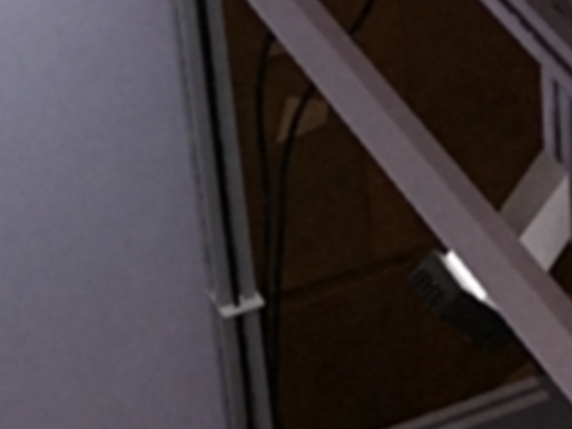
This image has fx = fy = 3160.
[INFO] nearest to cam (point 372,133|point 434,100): Point 372,133
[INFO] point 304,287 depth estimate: 10 feet
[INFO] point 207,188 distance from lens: 8 feet
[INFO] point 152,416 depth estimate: 8 feet
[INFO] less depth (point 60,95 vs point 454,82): Point 60,95
